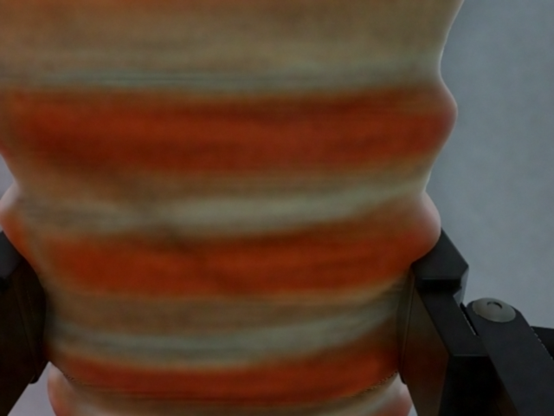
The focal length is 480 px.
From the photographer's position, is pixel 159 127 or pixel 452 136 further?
pixel 452 136

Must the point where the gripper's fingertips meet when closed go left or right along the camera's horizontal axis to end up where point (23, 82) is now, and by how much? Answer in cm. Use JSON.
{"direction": "left", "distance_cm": 1.9}

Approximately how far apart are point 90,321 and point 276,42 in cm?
4.3

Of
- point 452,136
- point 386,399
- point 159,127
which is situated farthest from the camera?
point 452,136

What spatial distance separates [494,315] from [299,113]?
0.030 meters

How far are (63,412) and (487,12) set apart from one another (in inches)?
4.35

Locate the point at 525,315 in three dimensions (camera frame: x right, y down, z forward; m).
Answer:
(0.070, 0.030, 0.135)

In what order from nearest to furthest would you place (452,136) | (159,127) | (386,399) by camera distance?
1. (159,127)
2. (386,399)
3. (452,136)

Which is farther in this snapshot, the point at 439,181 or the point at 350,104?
the point at 439,181

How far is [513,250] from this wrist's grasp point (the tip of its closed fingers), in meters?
0.086

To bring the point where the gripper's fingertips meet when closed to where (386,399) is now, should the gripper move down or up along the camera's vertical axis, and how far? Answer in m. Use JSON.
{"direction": "down", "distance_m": 0.021}

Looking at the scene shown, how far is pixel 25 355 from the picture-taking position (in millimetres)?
62

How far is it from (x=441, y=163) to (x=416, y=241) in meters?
0.062

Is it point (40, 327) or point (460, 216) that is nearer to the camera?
point (40, 327)

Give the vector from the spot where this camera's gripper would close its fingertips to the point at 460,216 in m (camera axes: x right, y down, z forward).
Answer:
(0.054, -0.007, 0.045)

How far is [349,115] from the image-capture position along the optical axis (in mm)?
50

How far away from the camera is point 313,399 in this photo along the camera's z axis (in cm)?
6.4

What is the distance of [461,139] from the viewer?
0.114 meters

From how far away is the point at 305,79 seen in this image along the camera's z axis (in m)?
0.050

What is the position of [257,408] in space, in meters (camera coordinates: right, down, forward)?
(-0.003, 0.027, 0.065)

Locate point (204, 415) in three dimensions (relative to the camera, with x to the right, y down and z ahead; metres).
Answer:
(-0.010, 0.029, 0.067)

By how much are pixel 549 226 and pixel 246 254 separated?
0.101 m

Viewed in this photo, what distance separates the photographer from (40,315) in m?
0.066

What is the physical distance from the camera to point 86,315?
63mm

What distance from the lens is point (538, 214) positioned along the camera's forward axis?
122 mm

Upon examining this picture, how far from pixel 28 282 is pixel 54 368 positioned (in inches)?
0.97

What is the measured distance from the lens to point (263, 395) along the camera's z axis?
63mm
